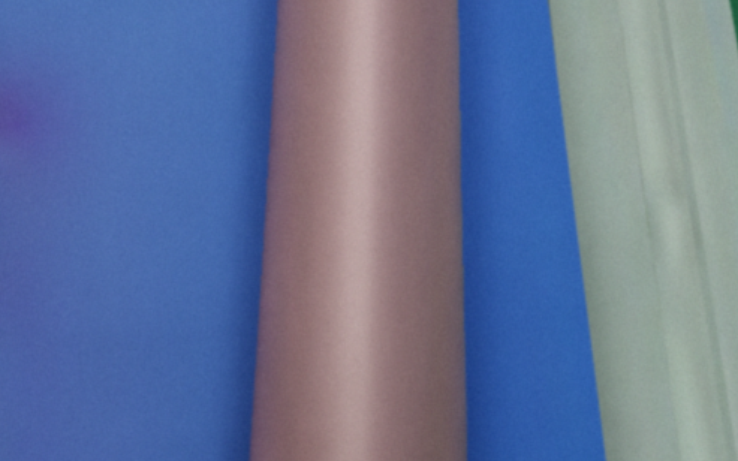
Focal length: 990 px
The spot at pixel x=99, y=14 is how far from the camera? 14.9 centimetres
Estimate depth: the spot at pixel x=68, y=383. 12.9 centimetres
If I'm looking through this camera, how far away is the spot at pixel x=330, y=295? 11.9 centimetres
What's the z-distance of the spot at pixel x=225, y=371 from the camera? 13.3 centimetres
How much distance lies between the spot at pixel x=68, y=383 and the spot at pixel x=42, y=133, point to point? 3.6 centimetres
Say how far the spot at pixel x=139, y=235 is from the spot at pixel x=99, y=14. 3.6 centimetres
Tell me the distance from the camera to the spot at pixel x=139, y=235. 13.8 centimetres
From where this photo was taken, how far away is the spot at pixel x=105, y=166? 14.0 centimetres
